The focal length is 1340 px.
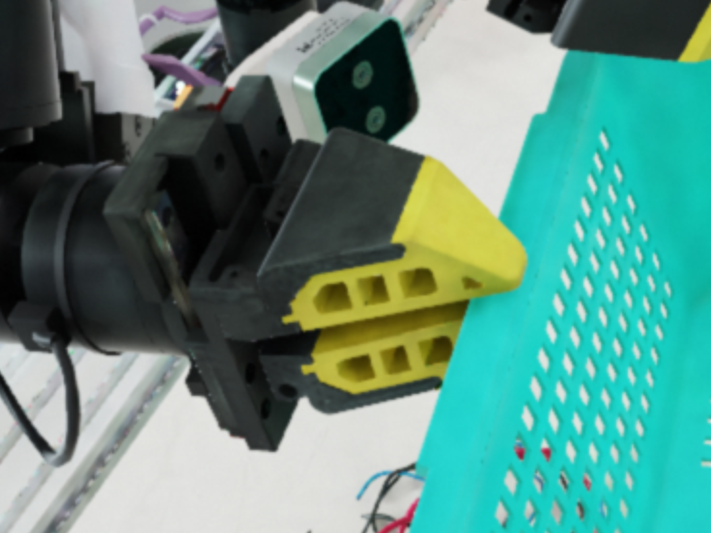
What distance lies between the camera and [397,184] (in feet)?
1.199

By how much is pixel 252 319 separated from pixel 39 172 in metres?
0.101

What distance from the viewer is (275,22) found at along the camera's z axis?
832mm

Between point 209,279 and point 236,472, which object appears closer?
point 209,279

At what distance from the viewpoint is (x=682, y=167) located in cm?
46.3

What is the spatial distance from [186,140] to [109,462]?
403mm

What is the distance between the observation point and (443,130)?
861mm

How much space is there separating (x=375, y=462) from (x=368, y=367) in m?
0.309

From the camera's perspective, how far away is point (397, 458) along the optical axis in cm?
68.6

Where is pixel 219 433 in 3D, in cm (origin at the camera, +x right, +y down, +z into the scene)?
(-7.2, 8.8, 71.2)

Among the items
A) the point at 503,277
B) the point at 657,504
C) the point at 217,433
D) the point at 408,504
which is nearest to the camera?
the point at 503,277

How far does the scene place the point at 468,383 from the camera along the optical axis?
34.3 cm

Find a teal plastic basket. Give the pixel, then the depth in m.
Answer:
[493,367], 0.345 m

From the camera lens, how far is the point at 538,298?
1.205ft

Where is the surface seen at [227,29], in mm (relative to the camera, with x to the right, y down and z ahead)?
(-80, -148, 850)

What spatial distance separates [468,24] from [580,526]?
0.613 metres

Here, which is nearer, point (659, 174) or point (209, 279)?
point (209, 279)

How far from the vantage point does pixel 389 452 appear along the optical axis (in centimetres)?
68.9
